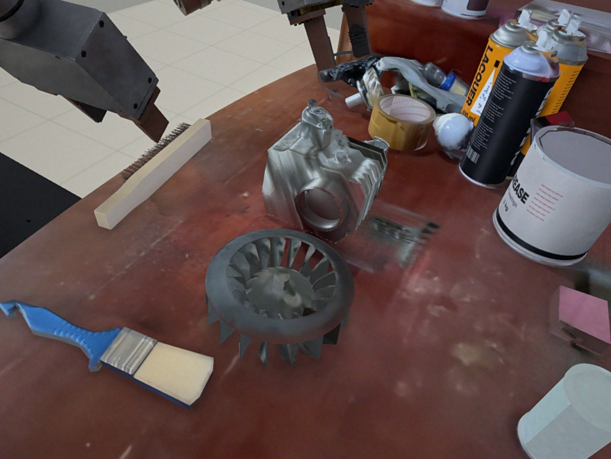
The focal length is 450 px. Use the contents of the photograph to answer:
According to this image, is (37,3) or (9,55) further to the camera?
(9,55)

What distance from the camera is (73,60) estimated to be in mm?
319

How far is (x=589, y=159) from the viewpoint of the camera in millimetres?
489

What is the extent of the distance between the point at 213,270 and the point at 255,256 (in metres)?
0.05

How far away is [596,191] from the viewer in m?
0.46

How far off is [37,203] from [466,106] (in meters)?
1.06

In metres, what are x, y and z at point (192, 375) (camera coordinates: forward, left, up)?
(0.363, 0.092, -0.118)

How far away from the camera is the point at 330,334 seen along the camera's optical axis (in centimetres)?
40.8

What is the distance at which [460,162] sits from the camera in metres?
0.67

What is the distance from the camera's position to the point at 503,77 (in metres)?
0.55

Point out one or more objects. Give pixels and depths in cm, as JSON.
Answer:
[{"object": "grey engine cylinder block", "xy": [348, 170], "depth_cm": 46.1}, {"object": "light wooden wire brush", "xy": [115, 211], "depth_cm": 47.9}, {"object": "white tin", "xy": [536, 205], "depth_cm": 50.2}, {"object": "dark grey cooling fan", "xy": [316, 307], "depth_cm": 41.4}, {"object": "black spray can", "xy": [512, 114], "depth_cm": 56.3}, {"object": "blue handled paint brush", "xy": [173, 375], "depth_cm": 36.1}]

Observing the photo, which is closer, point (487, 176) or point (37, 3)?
point (37, 3)

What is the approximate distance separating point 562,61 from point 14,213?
1208mm

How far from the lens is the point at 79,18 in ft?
1.08

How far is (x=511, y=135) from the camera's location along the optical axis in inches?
22.84

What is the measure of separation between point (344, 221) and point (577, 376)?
0.818 feet

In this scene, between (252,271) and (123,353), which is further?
(252,271)

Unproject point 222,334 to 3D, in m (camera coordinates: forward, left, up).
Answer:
(0.393, 0.073, -0.092)
